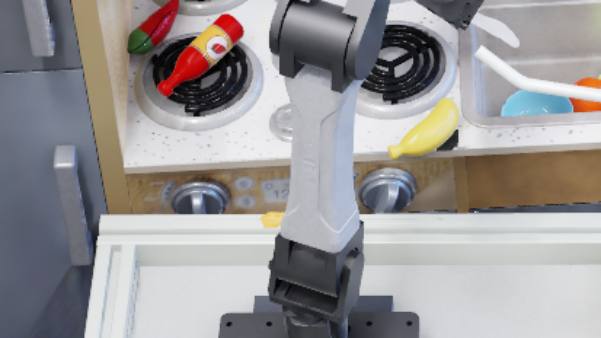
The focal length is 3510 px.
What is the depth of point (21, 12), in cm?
351.8
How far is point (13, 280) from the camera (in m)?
3.81
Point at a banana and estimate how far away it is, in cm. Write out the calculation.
Location: (412, 142)
Endpoints: (404, 155), (457, 107)
Size in pixels = sqrt((457 - 404)^2 + (155 - 107)^2) = 72 px
True size: about 7.8 cm
Depth = focal length * true size / size in pixels = 3510 * 7.8 / 72 = 380.2 cm
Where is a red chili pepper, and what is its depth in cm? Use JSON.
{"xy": [152, 25], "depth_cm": 378.4}
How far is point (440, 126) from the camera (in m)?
3.68
